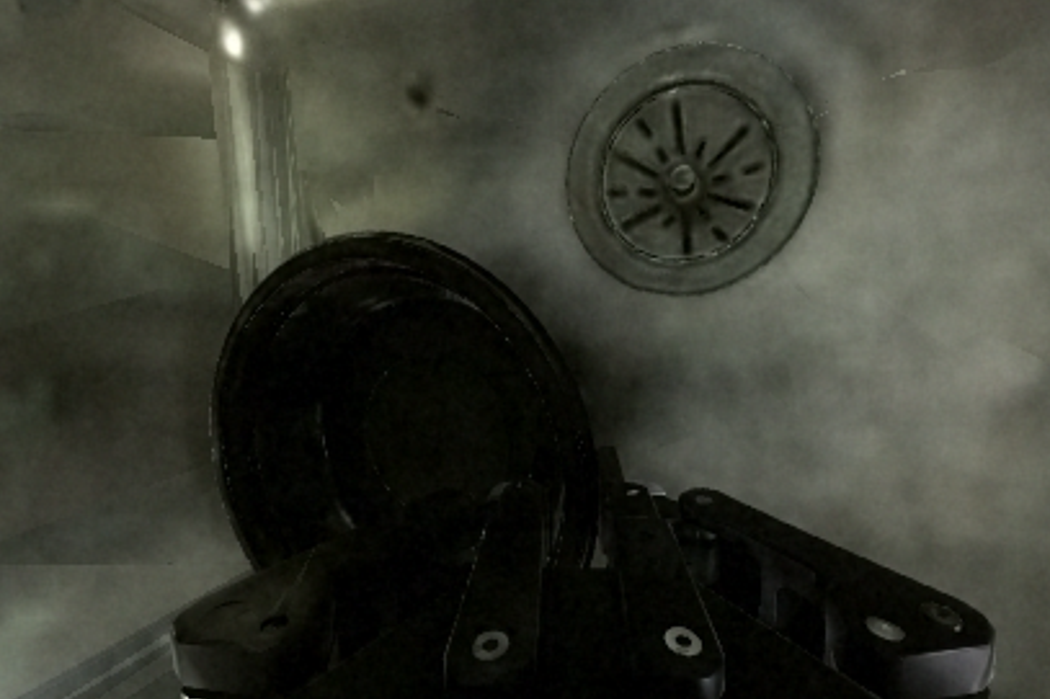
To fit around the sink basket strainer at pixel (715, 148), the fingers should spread 8.2cm.
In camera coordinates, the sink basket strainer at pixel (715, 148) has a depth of 20.3cm.
